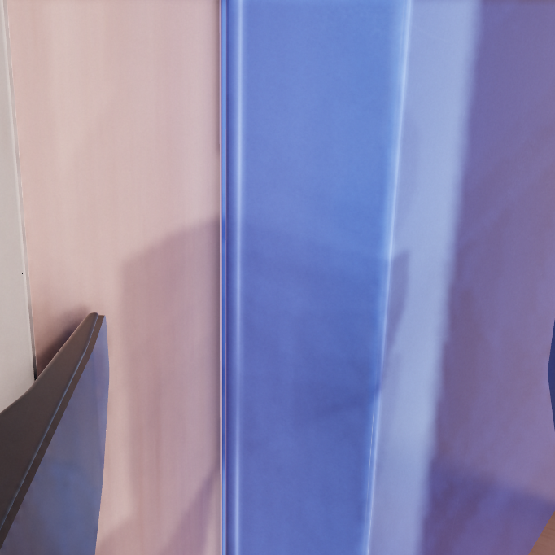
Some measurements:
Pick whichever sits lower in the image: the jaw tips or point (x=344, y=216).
the jaw tips

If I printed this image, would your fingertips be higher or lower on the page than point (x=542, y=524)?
higher

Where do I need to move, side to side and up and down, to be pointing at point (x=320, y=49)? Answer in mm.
1 left and 45 up

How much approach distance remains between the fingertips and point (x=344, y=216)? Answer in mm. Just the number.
22

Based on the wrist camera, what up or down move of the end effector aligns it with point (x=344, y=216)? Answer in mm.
15 up

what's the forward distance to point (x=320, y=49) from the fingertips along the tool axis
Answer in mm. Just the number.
25

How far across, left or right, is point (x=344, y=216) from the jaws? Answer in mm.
4 right

